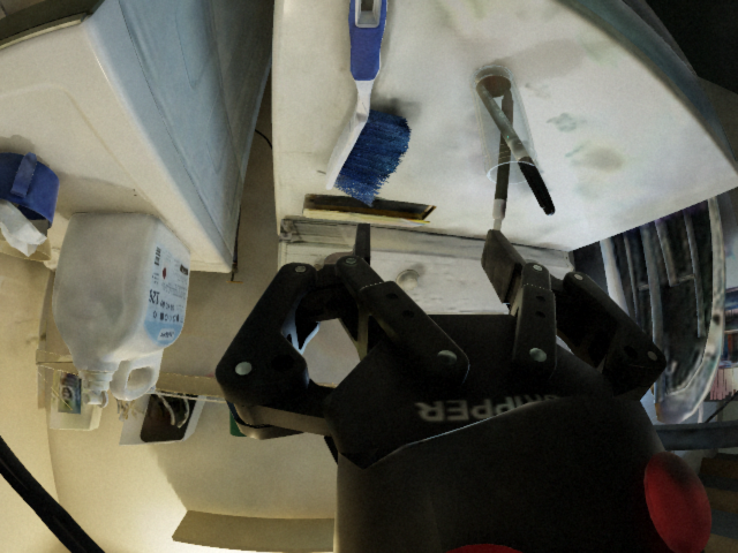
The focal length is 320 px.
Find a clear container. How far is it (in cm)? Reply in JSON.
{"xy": [494, 107], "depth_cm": 22.1}
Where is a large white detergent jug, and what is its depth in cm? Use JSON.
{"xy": [114, 286], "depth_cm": 30.7}
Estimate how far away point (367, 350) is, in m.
0.106
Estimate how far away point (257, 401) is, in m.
0.073
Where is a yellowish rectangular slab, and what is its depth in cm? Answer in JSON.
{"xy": [403, 222], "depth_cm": 55.9}
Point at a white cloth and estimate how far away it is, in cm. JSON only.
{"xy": [19, 229], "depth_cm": 17.2}
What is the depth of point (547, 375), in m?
0.070
